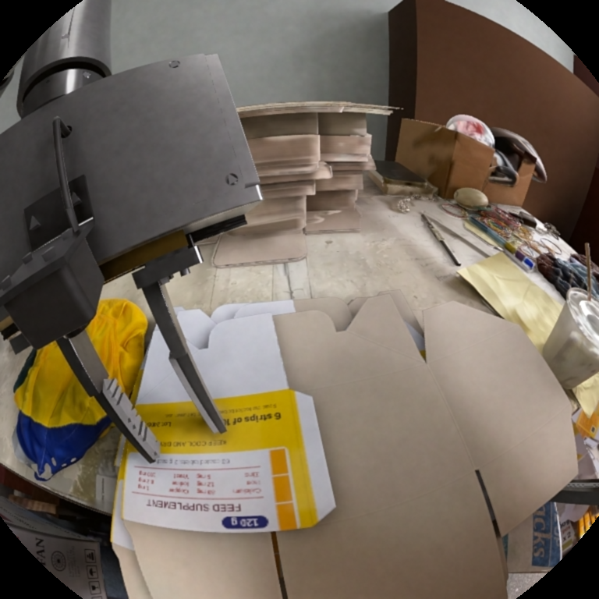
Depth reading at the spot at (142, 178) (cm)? 6.7
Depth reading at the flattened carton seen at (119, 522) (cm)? 7.2
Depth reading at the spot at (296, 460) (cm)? 10.0
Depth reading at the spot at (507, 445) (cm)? 8.9
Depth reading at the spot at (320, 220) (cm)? 31.1
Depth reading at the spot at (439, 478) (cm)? 8.9
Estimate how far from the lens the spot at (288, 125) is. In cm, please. 21.2
